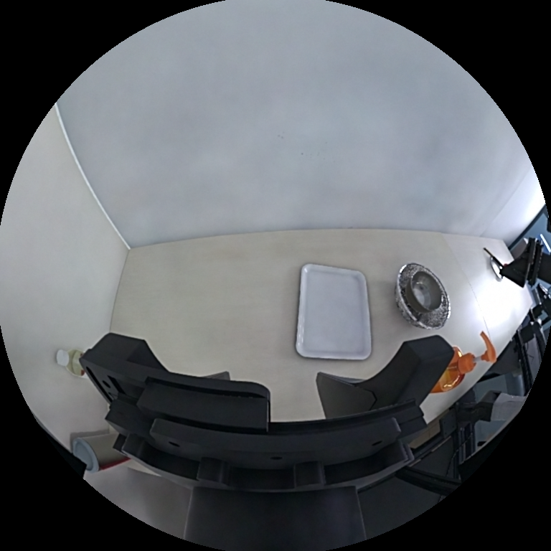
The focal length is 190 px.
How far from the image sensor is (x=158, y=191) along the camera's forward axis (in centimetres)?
40.6

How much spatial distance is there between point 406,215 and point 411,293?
353 millimetres

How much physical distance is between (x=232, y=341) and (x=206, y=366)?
0.285 feet

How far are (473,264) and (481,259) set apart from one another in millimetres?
168

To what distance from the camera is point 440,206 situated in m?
0.569

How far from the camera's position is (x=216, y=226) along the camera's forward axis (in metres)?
0.558

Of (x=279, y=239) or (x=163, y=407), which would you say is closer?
(x=163, y=407)

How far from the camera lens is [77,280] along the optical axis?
294mm

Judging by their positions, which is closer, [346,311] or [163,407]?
[163,407]

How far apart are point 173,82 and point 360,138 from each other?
0.432 m

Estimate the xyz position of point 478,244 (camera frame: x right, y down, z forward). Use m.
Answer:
(1.339, -0.206, 0.753)

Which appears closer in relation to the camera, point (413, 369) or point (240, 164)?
point (413, 369)

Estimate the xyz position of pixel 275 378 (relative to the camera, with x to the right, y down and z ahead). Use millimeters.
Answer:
(1, 229, 387)

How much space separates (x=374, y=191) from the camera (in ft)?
1.669

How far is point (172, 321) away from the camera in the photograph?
43.7 cm

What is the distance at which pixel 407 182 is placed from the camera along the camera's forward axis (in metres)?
0.473

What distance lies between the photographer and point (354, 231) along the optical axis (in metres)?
0.642
